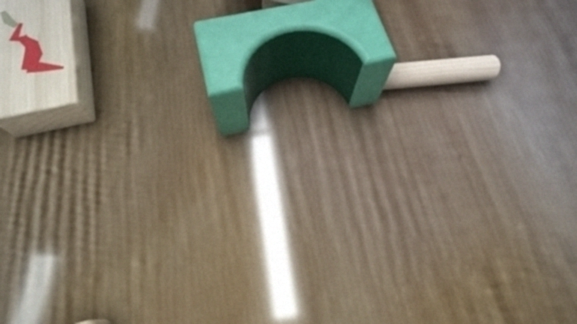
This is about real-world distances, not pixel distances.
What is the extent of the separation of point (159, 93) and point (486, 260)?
0.128 metres

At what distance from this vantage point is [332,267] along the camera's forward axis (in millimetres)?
120

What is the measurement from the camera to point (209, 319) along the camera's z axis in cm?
11.3

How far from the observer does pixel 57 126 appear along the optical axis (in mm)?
133

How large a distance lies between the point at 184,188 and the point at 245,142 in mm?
27

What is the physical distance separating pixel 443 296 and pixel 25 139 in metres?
0.151

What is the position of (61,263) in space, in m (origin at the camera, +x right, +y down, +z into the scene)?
(-0.071, 0.032, 0.118)

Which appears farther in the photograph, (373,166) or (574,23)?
(574,23)

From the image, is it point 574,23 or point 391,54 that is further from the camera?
point 574,23

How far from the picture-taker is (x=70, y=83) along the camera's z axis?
0.413 feet

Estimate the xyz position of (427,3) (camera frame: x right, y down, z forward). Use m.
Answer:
(0.060, -0.069, 0.162)

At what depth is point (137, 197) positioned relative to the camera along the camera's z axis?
0.127 meters

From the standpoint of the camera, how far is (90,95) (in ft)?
0.448

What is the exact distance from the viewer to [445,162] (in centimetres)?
13.5

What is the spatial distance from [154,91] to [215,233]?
0.060 metres

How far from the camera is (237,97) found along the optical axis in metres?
0.114

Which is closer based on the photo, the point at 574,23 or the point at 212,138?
the point at 212,138
